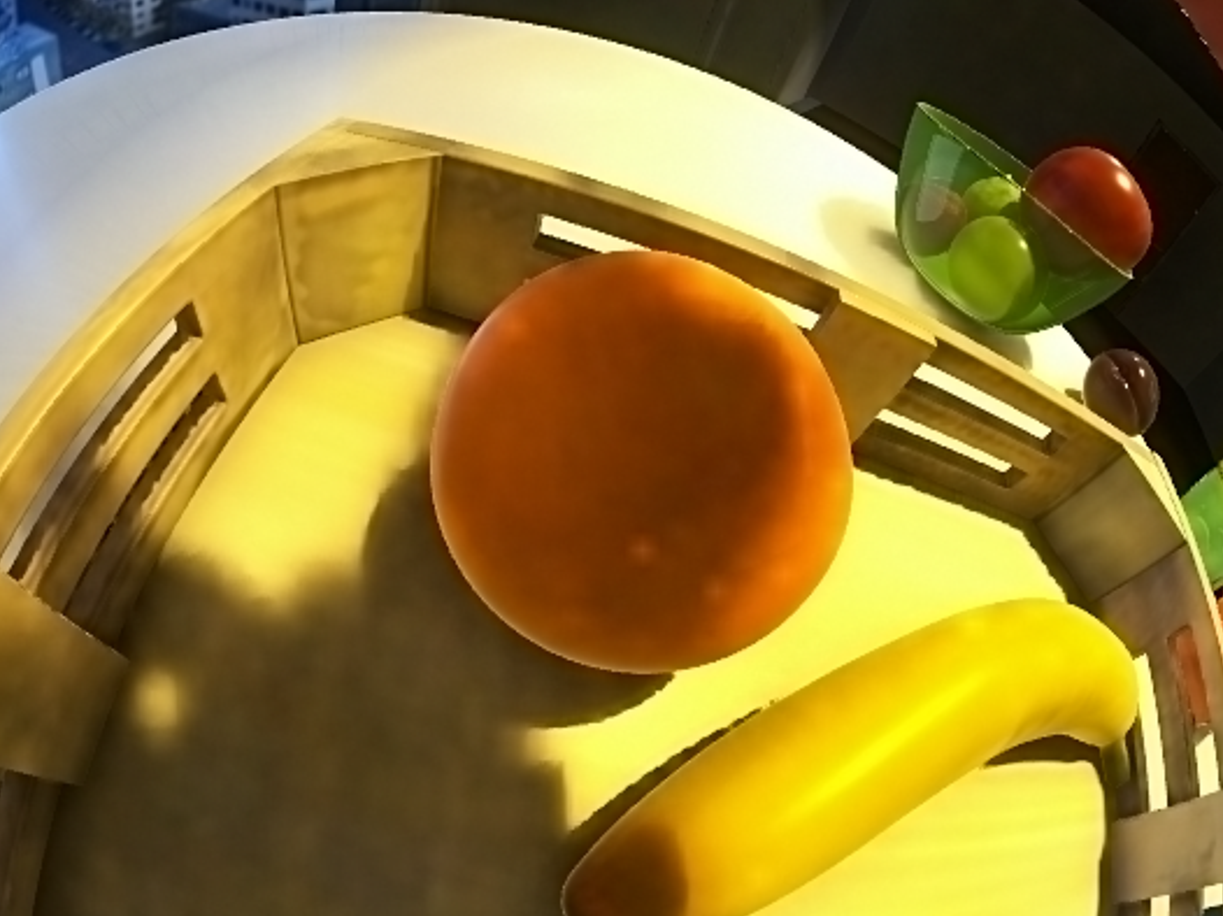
Checking the yellow banana near (677, 863) against the green bowl near (1010, 277), the farther from the camera turns out to be the green bowl.
The span of the orange fruit near (640, 521) from edge to edge is six centimetres.
The camera sees the orange fruit near (640, 521) at a depth of six centimetres.
